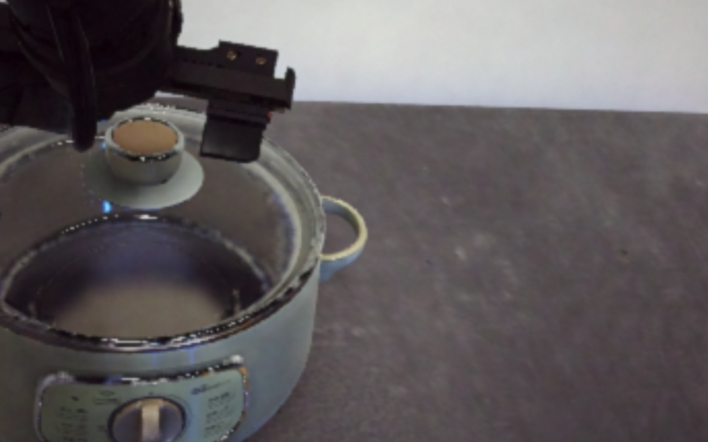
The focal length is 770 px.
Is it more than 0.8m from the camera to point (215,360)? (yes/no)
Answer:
No.
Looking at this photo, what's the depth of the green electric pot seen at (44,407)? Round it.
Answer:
Around 0.42m.
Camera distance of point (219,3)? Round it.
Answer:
Around 0.81m.
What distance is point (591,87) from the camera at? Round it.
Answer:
Around 1.00m.
